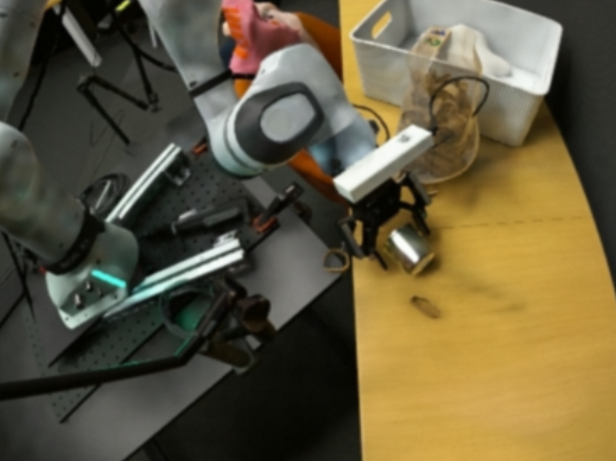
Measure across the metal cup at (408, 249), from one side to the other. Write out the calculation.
True size ≈ 5.6 cm
Edges: (396, 262), (422, 236)
Apparent size = sqrt((422 - 396)^2 + (262 - 236)^2) = 37 px
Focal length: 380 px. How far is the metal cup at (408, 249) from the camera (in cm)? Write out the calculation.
Depth = focal length * true size / apparent size = 380 * 5.6 / 37 = 57.5 cm
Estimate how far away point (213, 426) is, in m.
1.213
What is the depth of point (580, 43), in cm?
61.3
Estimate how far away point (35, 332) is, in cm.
61.2
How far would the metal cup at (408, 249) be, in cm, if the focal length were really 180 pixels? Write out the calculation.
Depth = focal length * true size / apparent size = 180 * 5.6 / 37 = 27.2 cm
